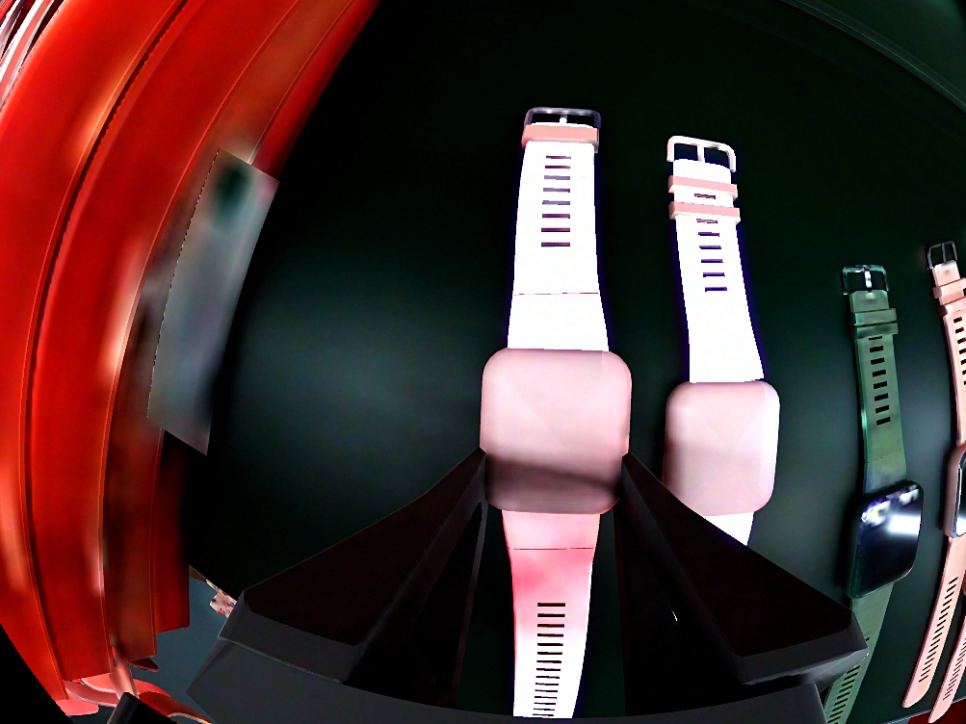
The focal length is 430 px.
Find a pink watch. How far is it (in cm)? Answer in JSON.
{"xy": [552, 507], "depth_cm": 9.9}
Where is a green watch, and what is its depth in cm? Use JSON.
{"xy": [896, 517], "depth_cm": 10.6}
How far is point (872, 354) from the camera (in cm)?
12.4
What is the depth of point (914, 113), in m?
0.141
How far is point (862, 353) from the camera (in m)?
0.125
